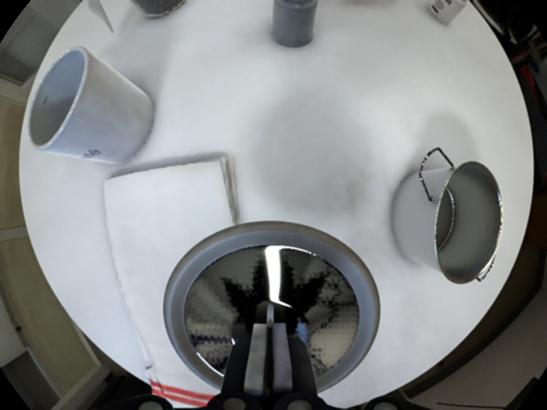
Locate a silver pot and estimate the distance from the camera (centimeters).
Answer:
[439, 230], 18.2 centimeters

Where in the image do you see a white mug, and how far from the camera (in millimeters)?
(69,92), 118 millimeters

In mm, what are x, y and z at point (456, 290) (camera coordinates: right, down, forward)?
(223, 105, 187)

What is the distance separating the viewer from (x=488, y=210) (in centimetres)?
13.0

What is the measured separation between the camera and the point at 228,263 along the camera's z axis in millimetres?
84

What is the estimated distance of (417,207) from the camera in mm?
142

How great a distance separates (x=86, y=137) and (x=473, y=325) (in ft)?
1.610

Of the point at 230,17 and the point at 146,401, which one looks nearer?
the point at 146,401

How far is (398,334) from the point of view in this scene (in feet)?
0.621

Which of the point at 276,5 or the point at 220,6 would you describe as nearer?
the point at 276,5

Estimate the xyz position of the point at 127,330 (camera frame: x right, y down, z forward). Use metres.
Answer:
(-0.174, 0.150, 0.191)

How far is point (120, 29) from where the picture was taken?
0.174 meters

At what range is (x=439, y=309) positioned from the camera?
0.188m

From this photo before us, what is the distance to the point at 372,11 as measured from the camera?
17.2 cm

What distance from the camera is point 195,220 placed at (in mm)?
172

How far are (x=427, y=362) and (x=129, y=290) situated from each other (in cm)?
38.2

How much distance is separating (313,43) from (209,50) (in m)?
0.105

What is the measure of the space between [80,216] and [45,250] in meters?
0.117

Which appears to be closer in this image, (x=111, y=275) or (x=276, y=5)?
(x=276, y=5)
